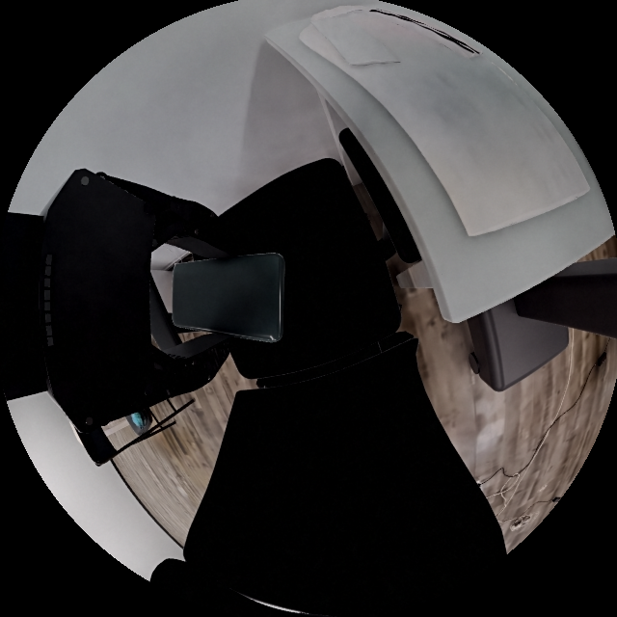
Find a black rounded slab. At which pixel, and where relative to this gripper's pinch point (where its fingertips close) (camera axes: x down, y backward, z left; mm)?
[228,309], offset (12, 18, -10)

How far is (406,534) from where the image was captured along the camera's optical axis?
15.3cm

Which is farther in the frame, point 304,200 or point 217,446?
point 217,446

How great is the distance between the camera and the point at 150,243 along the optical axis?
6.7cm

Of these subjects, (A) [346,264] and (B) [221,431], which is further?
(B) [221,431]

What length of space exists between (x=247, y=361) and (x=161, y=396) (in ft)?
1.592

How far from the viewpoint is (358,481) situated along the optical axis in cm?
25.6

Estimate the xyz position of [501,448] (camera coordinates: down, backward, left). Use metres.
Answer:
(0.812, -0.711, -1.119)

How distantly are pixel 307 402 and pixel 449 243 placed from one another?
0.402m

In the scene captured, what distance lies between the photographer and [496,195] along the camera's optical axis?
0.118 m

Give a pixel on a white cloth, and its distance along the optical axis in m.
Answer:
(476, 144), 0.113 m

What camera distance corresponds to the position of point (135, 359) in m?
0.061

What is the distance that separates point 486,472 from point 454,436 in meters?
0.492

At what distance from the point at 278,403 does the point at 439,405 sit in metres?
0.818

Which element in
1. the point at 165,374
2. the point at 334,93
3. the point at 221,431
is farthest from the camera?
the point at 221,431

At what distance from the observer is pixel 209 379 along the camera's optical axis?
13.2cm

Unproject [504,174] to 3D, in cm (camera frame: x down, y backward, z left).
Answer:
(-11.8, -10.8, -17.2)

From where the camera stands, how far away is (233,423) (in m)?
0.428

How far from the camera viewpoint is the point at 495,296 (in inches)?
5.55
